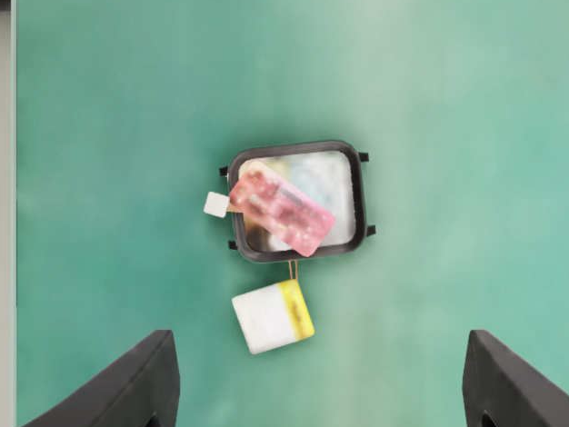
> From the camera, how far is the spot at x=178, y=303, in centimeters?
21.9 cm.
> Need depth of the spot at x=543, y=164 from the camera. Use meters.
0.209 m.
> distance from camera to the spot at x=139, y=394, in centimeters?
9.5 cm.
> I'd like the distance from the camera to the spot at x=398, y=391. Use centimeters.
21.8 cm.
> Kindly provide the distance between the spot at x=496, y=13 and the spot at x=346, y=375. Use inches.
5.1 in.
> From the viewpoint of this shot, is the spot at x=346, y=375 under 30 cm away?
Yes.
